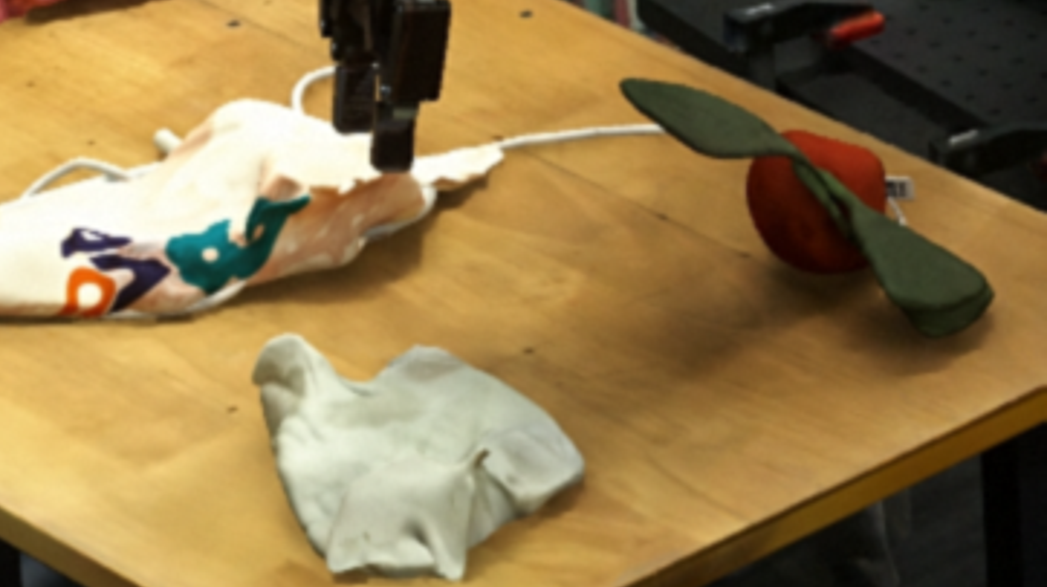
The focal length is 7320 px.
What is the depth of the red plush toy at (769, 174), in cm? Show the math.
Physical size ≈ 21.8 cm
Edge pixels: (628, 100), (994, 294)
Size in pixels = sqrt((994 - 628)^2 + (294 - 100)^2) = 414 px
Distance = focal length * physical size / size in pixels = 7320 * 21.8 / 414 = 385.4 cm
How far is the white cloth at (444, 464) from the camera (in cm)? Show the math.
Physical size ≈ 16.0 cm
Edge pixels: (272, 452), (584, 475)
Size in pixels = sqrt((584 - 272)^2 + (475 - 452)^2) = 313 px
Distance = focal length * physical size / size in pixels = 7320 * 16.0 / 313 = 374.2 cm
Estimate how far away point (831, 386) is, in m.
3.826
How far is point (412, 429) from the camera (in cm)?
379.5
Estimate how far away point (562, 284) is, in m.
3.963
